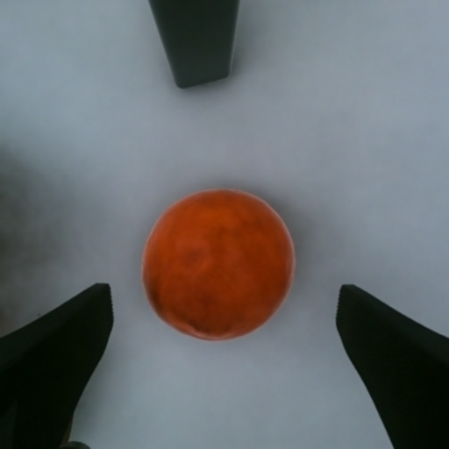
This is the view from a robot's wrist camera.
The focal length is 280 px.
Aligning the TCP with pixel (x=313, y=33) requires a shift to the right.
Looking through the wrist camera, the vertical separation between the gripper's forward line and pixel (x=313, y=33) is 124 mm up.
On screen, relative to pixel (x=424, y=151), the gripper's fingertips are lower.
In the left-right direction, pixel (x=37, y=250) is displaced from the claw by 111 mm left.
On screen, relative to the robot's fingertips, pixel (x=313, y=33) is higher.
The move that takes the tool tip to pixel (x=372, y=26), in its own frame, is 88 mm right, 128 mm up and 92 mm forward.
